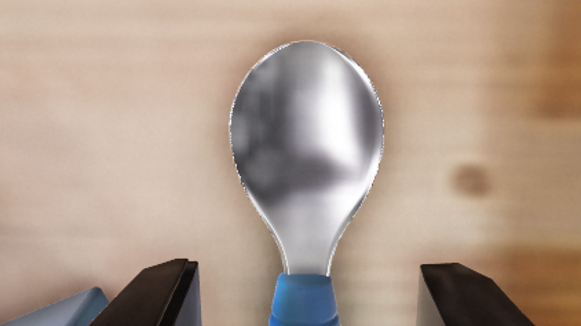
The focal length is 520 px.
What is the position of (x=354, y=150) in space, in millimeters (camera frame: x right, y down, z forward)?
(13, -3, 108)

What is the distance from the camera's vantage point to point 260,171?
0.362 feet

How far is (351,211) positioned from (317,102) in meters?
0.025

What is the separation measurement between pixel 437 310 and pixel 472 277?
13 millimetres

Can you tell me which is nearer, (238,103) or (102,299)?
(238,103)

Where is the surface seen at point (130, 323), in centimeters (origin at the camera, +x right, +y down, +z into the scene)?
(-2.5, 2.5, 8.3)

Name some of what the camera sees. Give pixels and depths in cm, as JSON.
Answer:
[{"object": "spoon", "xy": [282, 142], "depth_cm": 10.9}]

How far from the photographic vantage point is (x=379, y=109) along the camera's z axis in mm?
102

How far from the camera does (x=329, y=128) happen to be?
10.7 centimetres

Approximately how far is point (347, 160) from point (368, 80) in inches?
0.71

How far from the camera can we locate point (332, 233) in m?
0.115

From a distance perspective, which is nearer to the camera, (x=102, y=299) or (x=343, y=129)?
(x=343, y=129)

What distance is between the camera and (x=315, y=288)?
116 mm

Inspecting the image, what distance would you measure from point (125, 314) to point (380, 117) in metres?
0.058

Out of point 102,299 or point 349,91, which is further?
point 102,299

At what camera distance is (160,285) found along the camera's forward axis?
94 mm

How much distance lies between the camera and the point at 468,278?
0.327 feet

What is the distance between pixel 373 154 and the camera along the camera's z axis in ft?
0.351
